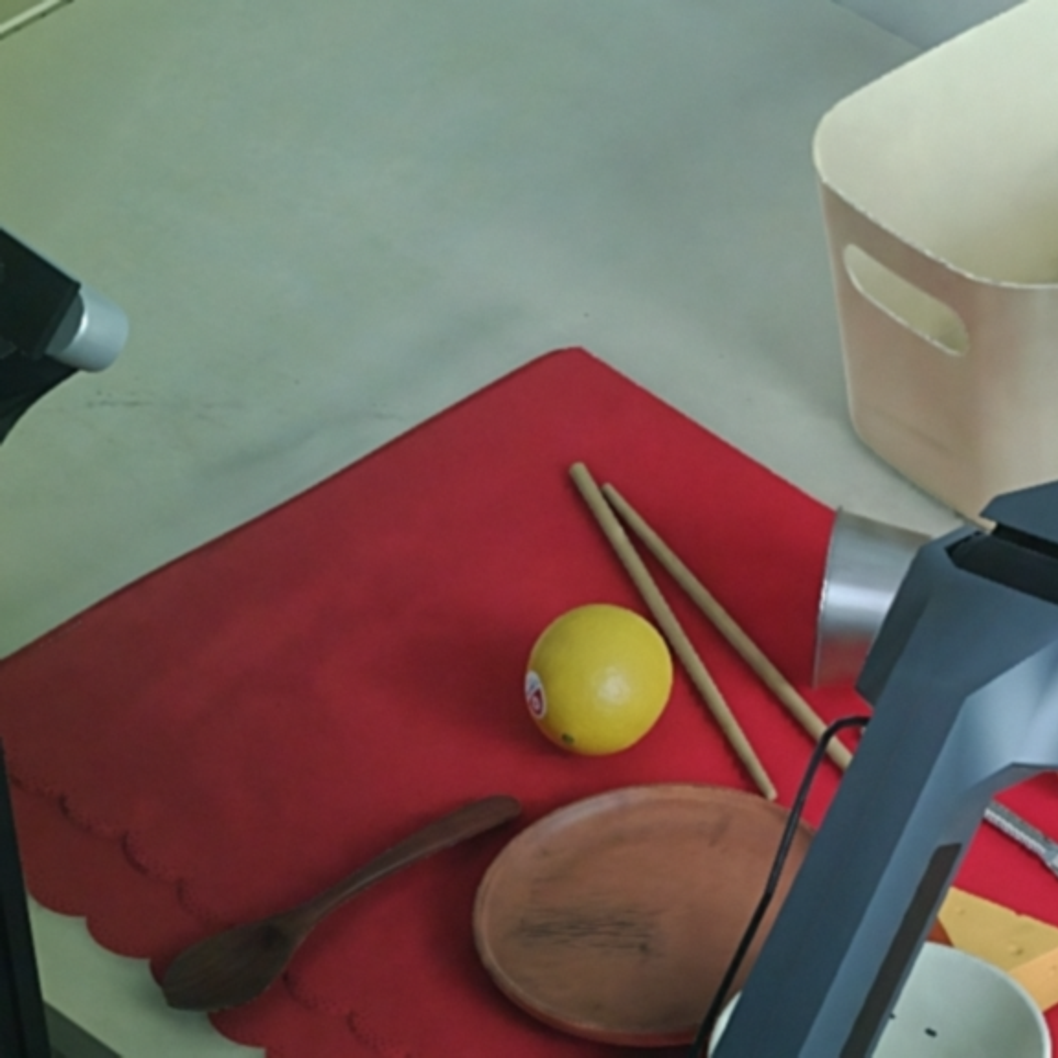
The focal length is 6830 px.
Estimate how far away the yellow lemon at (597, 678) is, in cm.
275.9
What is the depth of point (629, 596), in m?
2.88
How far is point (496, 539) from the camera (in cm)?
291.6
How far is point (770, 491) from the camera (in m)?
2.93
